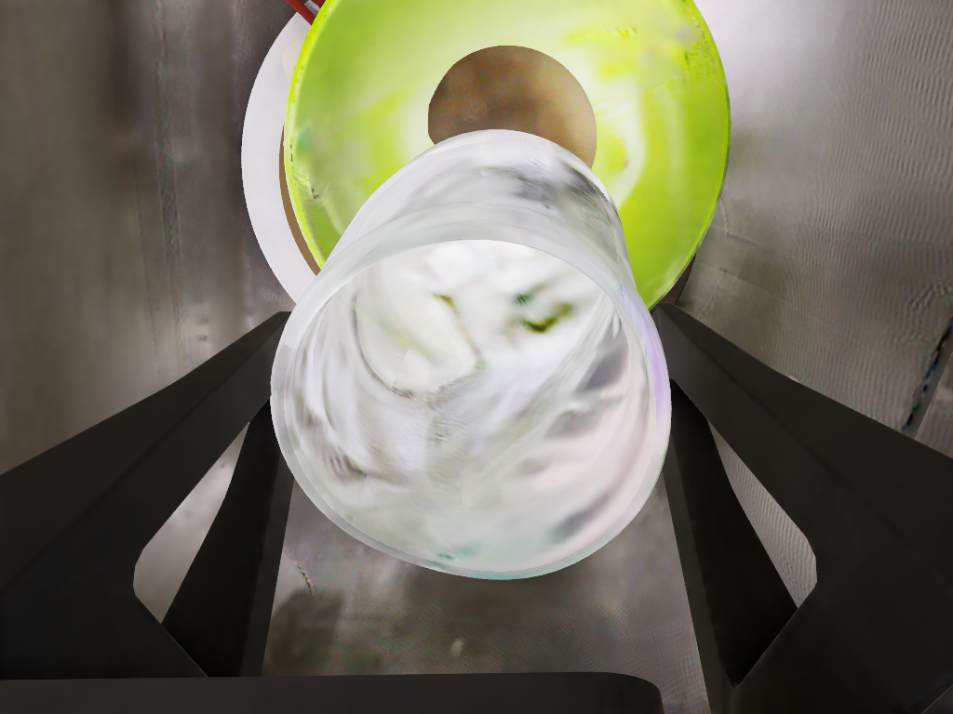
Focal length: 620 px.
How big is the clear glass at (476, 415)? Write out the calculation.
Real span ~ 8.4 cm
Edges: (397, 172), (530, 577)
Apparent span = sqrt((530 - 397)**2 + (577 - 172)**2) = 426 px
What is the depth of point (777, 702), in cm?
7.5
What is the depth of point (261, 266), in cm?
30.4
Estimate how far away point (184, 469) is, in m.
0.076
